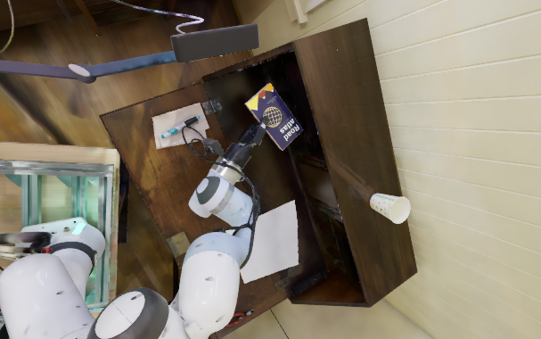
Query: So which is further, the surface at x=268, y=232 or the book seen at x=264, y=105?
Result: Between the surface at x=268, y=232 and the book seen at x=264, y=105, the object deeper in the scene is the surface at x=268, y=232.
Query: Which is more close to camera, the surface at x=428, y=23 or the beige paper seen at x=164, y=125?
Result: In the comparison between the surface at x=428, y=23 and the beige paper seen at x=164, y=125, the closer to the camera is the surface at x=428, y=23.
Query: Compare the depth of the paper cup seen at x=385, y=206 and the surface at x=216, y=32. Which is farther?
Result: Between the paper cup seen at x=385, y=206 and the surface at x=216, y=32, the one lying at greater depth is the paper cup seen at x=385, y=206.
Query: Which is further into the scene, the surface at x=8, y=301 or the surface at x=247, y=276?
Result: Given the surface at x=8, y=301 and the surface at x=247, y=276, the farther one from the lens is the surface at x=247, y=276.
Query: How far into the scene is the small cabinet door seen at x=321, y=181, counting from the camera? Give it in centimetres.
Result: The estimated depth of the small cabinet door seen at x=321, y=181 from the camera is 101.2 cm.
